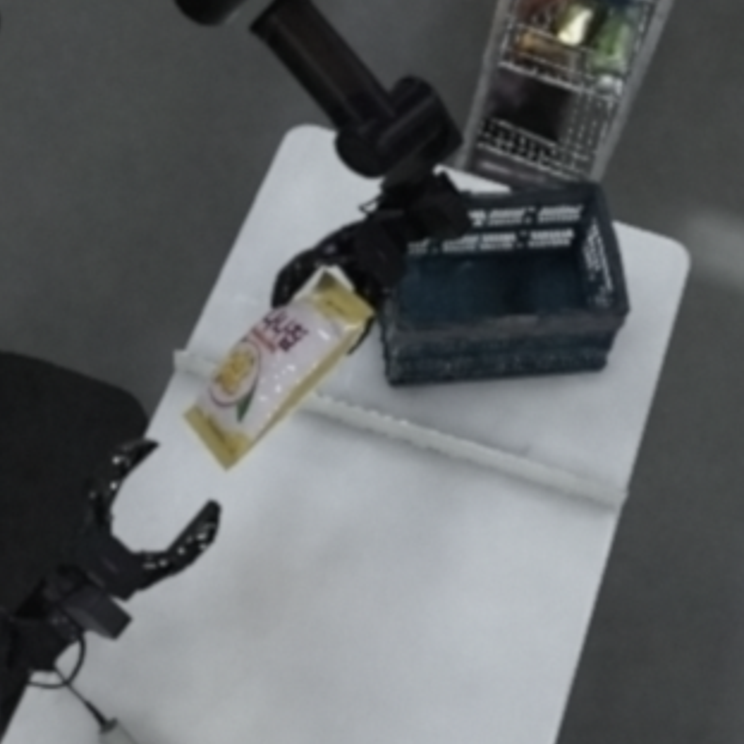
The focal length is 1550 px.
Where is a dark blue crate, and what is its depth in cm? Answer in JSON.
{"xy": [458, 305], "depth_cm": 210.1}
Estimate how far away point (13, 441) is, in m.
2.466
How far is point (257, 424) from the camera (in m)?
1.605
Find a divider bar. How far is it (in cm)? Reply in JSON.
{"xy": [606, 496], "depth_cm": 196.8}
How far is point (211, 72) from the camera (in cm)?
319.1
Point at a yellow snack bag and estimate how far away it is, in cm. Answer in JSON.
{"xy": [269, 379], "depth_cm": 161.7}
